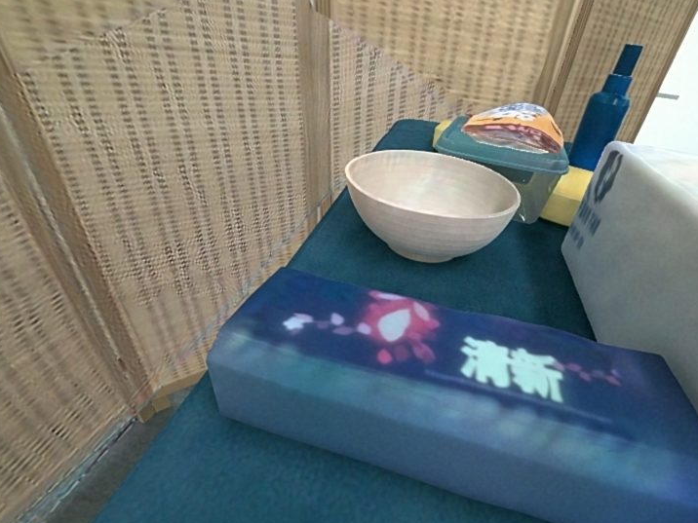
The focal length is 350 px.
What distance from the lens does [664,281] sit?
0.443ft

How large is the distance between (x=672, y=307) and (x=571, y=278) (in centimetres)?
11.3

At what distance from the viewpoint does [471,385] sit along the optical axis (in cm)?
10.9

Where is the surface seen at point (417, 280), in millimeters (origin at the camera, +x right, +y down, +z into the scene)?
(47, 13, 226)

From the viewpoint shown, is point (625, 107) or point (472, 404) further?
point (625, 107)

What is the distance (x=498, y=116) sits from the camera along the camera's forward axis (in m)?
0.289

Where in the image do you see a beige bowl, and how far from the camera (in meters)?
[462,211], 0.274 meters

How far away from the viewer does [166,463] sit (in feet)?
0.437

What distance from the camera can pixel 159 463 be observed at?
0.437ft

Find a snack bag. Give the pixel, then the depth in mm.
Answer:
(521, 125), 270 mm

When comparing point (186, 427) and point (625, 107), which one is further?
point (625, 107)

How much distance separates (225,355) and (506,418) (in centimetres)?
9.4

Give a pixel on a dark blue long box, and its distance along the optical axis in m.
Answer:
(592, 436), 0.095 m

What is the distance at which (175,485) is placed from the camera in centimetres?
12.7

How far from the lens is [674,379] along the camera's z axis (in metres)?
0.111

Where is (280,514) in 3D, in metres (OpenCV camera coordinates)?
(-0.021, 0.083, 0.119)

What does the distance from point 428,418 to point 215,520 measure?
0.075m

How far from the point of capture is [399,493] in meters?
0.122

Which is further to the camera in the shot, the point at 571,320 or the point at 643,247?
the point at 571,320
